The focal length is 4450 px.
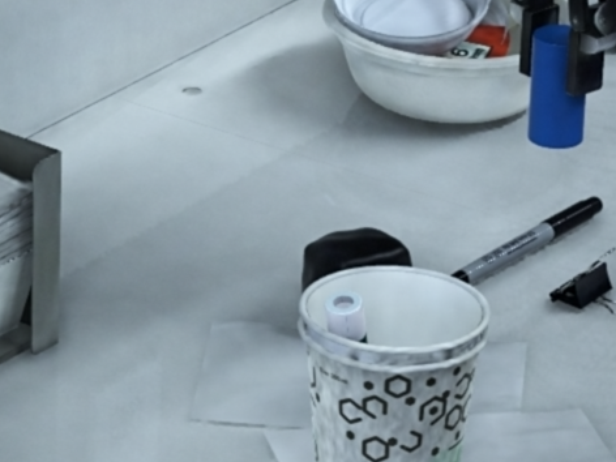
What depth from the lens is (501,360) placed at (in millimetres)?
2309

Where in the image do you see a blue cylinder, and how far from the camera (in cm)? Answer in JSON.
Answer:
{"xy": [554, 128], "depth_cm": 235.4}

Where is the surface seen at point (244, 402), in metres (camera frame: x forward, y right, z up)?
(2.258, -0.032, -0.087)

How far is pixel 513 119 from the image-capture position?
260.5 centimetres

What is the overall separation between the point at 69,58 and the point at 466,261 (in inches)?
11.39

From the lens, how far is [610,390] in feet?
7.52

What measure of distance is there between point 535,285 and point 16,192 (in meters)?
0.31

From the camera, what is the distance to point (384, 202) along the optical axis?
8.173ft

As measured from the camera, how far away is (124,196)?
2.48m

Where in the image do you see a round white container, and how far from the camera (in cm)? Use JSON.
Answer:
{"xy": [381, 11], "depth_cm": 261.5}

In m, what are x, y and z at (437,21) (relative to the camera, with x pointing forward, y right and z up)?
(2.602, 0.076, 0.123)

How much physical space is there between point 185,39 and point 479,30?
184mm

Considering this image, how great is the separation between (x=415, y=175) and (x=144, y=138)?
160 millimetres

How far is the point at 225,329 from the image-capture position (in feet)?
7.65

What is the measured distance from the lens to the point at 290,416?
7.369 ft

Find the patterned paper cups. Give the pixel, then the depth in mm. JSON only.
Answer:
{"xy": [366, 428], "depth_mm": 2068}

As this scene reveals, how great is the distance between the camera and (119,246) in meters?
2.42
